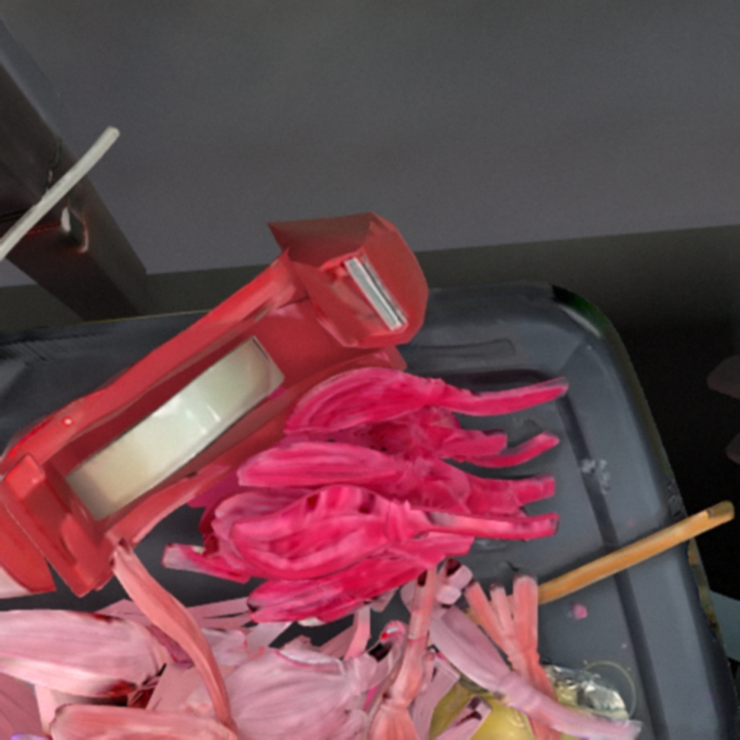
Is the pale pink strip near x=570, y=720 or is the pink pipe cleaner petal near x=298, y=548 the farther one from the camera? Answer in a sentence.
The pale pink strip sits farther back.
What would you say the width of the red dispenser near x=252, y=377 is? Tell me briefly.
The red dispenser near x=252, y=377: about 0.9 in.
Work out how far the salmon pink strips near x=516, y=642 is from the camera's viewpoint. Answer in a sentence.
Its depth is about 25.1 in.
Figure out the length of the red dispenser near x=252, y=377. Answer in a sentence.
I'd put the red dispenser near x=252, y=377 at 3.7 in.
